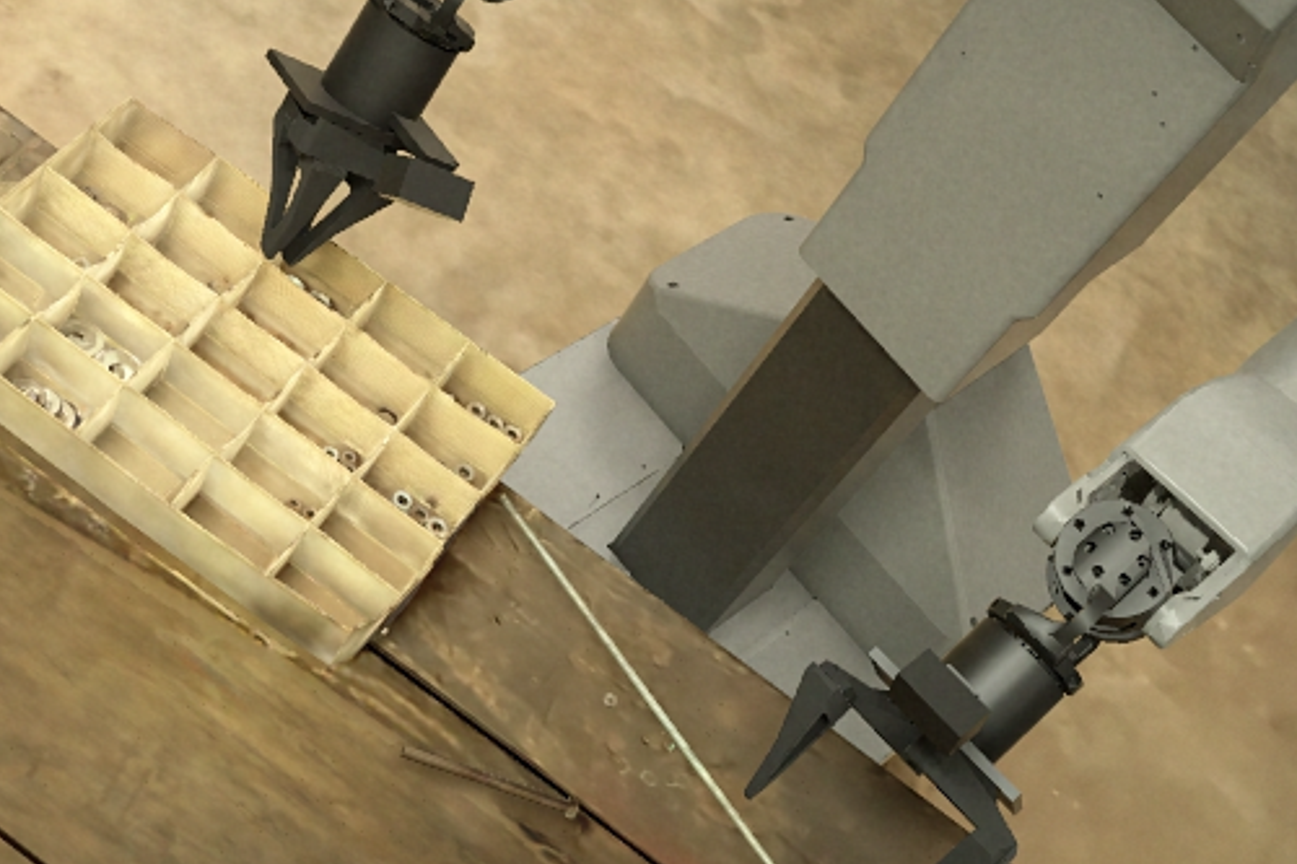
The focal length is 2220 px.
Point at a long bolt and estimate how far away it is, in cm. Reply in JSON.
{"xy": [486, 779], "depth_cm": 119.8}
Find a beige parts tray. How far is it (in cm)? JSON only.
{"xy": [211, 499], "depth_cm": 124.0}
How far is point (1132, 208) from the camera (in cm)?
149.9
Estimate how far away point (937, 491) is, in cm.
200.1
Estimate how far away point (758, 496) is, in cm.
189.3
